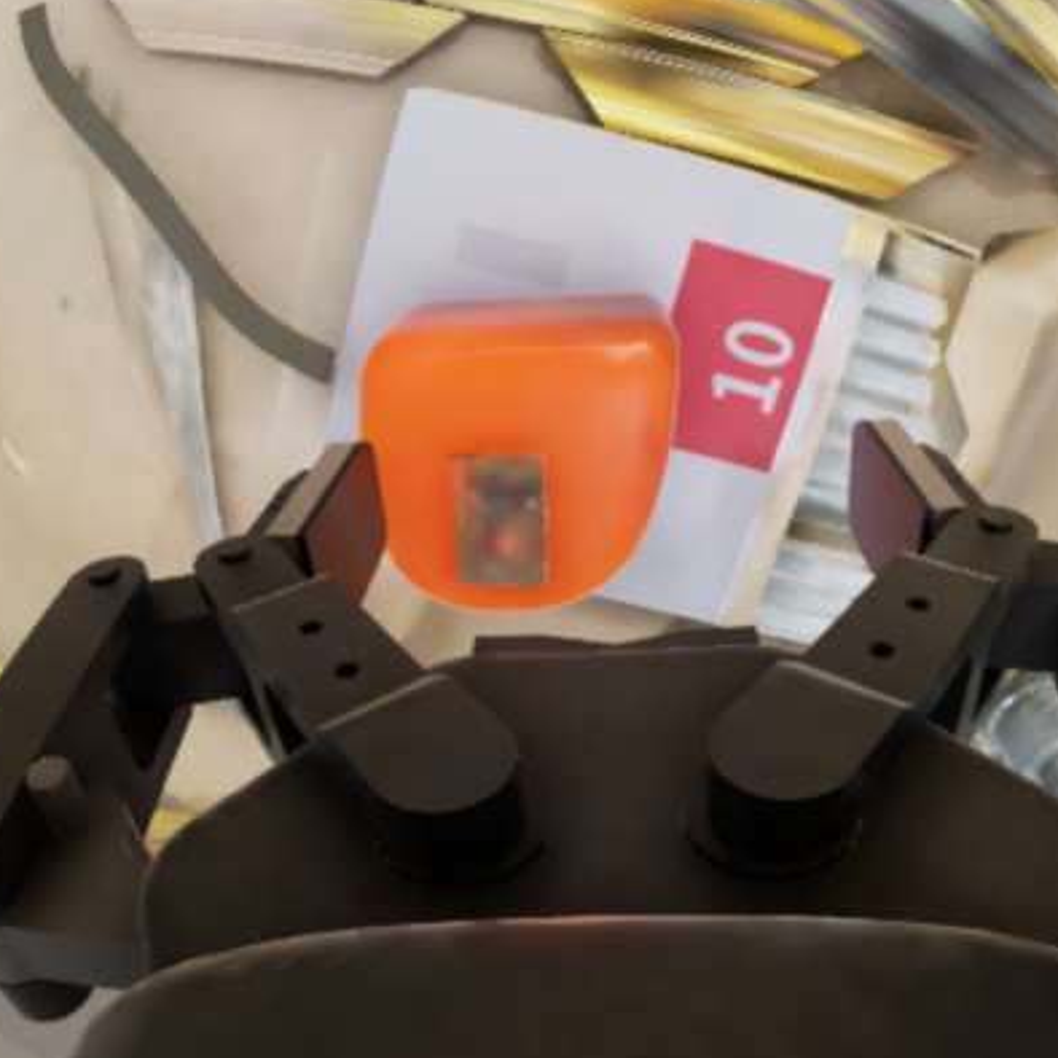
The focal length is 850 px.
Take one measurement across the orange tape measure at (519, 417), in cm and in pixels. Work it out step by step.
Physical size: about 7.3 cm
Edge pixels: (519, 296), (519, 612)
Size in pixels = 612 - 296 = 316 px
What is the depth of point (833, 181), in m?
0.216
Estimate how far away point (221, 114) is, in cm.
21.4
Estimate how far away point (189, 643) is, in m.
0.100
